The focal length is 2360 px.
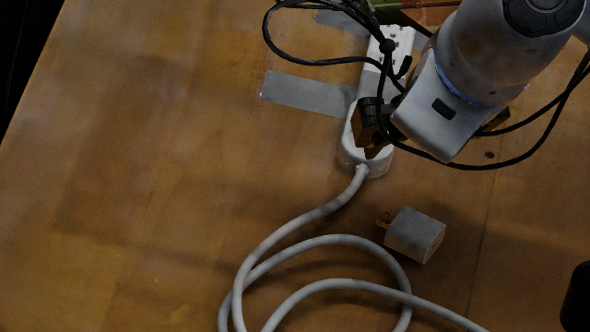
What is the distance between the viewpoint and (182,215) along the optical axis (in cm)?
214.7

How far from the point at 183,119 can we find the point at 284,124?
0.097 metres

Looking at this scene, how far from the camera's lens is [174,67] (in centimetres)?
230.0

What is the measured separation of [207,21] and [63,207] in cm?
31.8

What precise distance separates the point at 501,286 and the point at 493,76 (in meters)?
0.302

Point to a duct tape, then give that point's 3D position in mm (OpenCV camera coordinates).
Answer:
(293,88), at (-1, -76, 2304)

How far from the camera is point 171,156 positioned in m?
2.204

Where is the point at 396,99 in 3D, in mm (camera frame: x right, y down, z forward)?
(89, -58, 2056)

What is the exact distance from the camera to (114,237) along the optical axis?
2113 mm

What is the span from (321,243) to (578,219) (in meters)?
0.272

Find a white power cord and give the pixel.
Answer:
[242,281]

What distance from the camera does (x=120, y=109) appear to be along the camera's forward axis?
224.3cm

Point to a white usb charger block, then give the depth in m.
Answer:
(418, 241), 2.131 m

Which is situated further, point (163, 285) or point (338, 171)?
point (338, 171)

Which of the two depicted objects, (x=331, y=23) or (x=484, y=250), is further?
(x=331, y=23)

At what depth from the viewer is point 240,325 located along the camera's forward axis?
2.016 meters

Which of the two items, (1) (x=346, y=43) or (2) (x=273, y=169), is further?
(1) (x=346, y=43)

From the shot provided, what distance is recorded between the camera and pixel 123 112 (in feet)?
7.348

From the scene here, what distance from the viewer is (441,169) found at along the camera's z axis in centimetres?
224.8

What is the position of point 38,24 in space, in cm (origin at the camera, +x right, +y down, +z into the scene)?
(-26.1, -14.4, 239.3)
